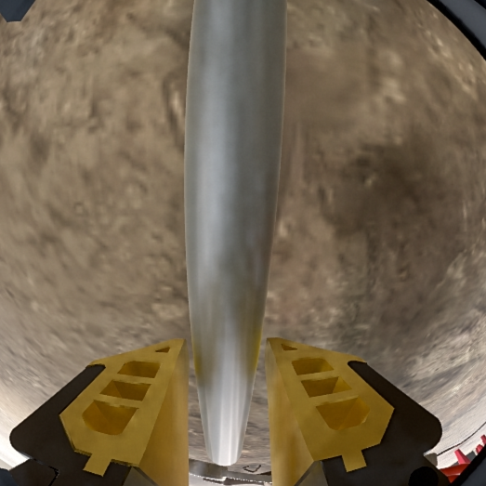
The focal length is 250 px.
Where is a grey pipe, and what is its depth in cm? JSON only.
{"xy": [229, 44], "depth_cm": 4.2}
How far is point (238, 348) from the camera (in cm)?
6.6
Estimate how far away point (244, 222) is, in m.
0.054
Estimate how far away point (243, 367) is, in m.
0.071
